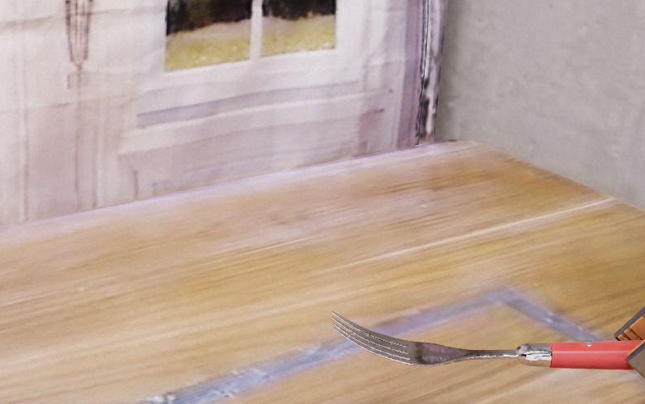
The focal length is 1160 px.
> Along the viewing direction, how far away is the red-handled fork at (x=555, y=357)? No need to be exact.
0.57 m
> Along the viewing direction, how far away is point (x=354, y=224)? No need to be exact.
0.88 m
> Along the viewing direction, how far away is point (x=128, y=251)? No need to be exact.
0.80 m
